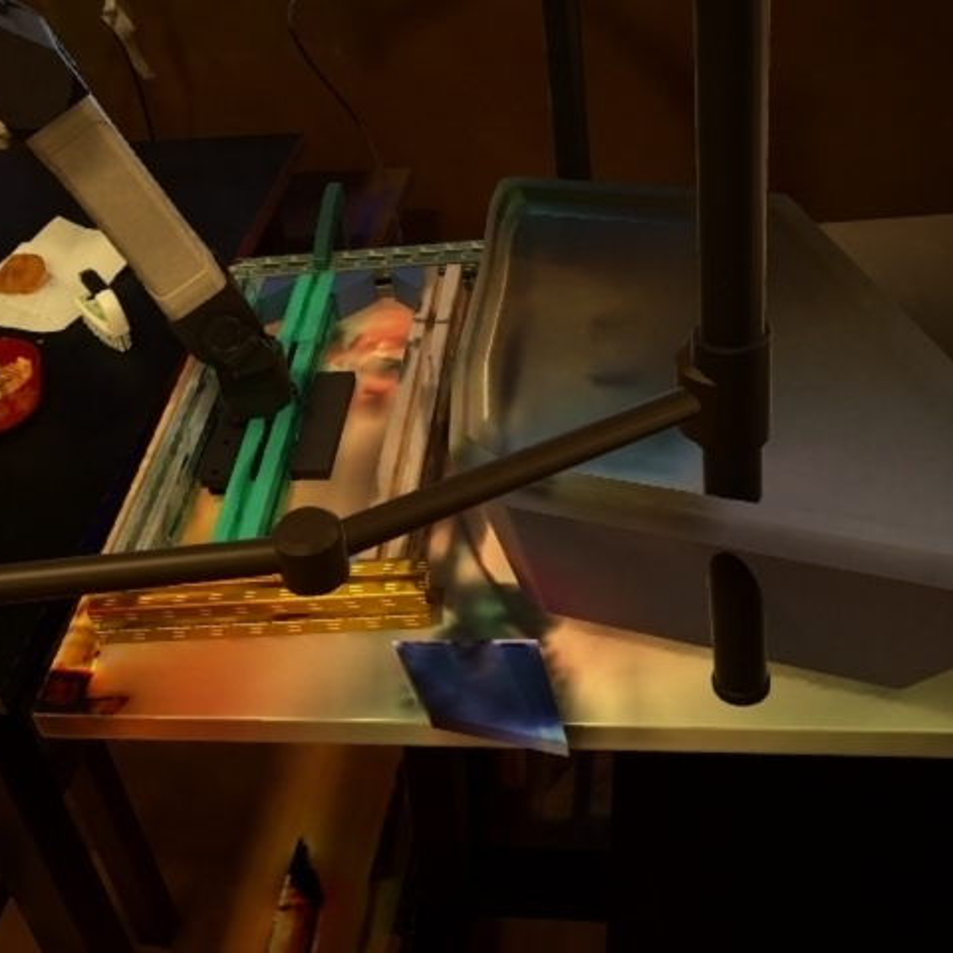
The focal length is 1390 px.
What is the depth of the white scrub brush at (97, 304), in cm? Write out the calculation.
Physical size ≈ 9.5 cm
Endpoints: (81, 272), (121, 351)
Size in the image = √((121 − 81)² + (351 − 272)²) = 89 px
Depth = focal length × physical size / size in the image = 1390 × 9.5 / 89 = 148.4 cm
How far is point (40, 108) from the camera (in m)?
0.97
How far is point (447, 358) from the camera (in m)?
1.24
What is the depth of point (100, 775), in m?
1.56
